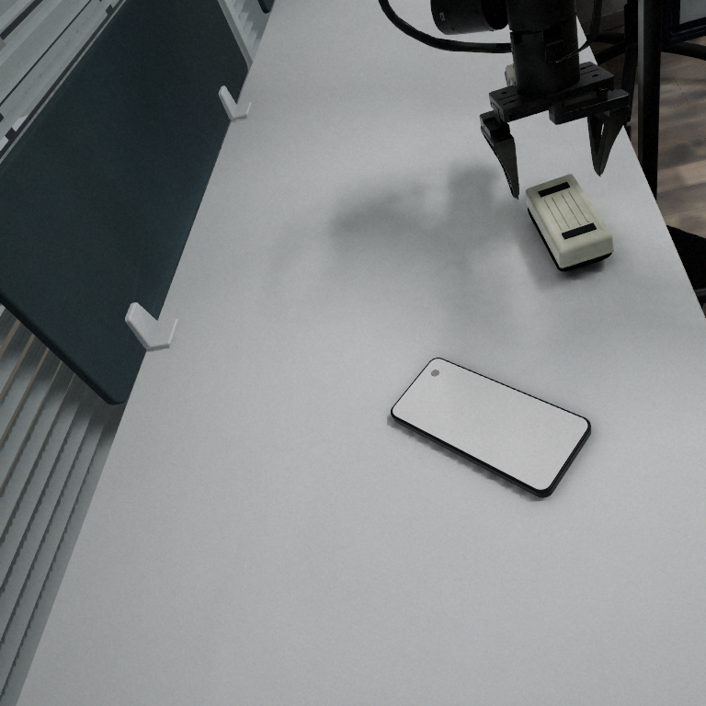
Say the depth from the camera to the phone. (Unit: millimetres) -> Approx. 518mm.
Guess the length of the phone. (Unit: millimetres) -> Approx. 159mm.
